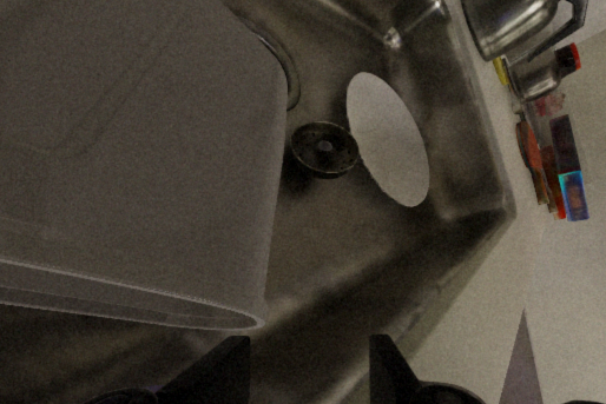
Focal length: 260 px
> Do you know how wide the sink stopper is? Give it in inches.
3.1
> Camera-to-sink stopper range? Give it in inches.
12.1
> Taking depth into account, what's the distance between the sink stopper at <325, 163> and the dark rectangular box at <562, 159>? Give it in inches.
42.6
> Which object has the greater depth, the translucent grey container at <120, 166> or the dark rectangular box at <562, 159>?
dark rectangular box
